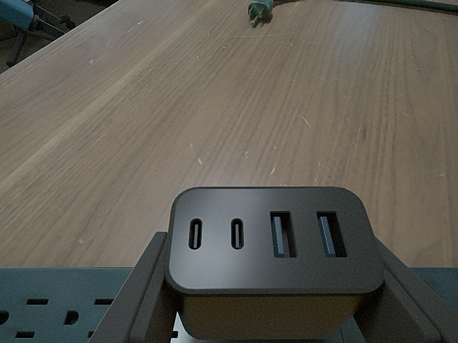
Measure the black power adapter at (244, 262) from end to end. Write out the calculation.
True size: about 5.2 cm
Edges: (163, 263), (383, 262)
Size in pixels = sqrt((383 - 163)^2 + (263 - 262)^2) = 220 px
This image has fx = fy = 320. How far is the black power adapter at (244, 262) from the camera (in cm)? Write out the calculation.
Depth = focal length * true size / size in pixels = 320 * 5.2 / 220 = 7.6 cm
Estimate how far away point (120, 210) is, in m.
0.206
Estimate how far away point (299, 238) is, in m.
0.080
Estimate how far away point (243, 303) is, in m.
0.076
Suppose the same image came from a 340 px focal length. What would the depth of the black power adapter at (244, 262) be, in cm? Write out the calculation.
Depth = focal length * true size / size in pixels = 340 * 5.2 / 220 = 8.0 cm
